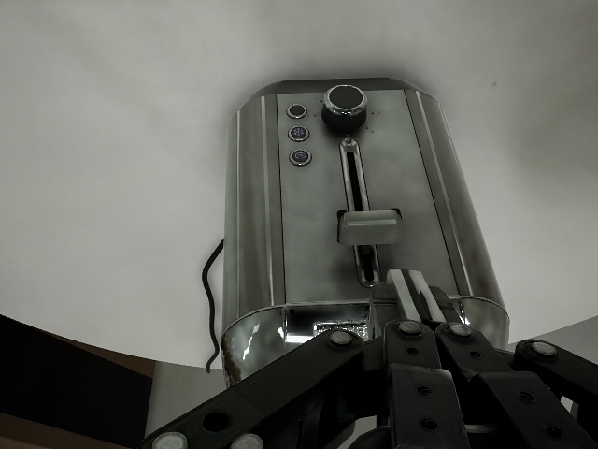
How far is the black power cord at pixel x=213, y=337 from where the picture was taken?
Seen from the camera, the black power cord at pixel x=213, y=337 lies at a depth of 554 millimeters.
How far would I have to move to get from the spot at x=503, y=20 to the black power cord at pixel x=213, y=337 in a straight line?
The actual distance between the spot at x=503, y=20 and the black power cord at pixel x=213, y=337 is close to 425 millimeters.
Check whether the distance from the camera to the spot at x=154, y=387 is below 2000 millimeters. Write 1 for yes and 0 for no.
1
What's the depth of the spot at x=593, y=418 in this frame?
The z-distance from the camera to the spot at x=593, y=418 is 102 millimeters.
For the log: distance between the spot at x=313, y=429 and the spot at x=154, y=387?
Measured point to point, the spot at x=313, y=429 and the spot at x=154, y=387 are 1057 millimeters apart.
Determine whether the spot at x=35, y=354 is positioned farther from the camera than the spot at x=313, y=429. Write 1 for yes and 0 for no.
1
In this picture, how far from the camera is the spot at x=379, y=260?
The spot at x=379, y=260 has a depth from the camera of 232 millimeters.
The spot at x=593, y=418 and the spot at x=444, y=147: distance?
From the spot at x=593, y=418 to the spot at x=444, y=147 it is 199 millimeters.
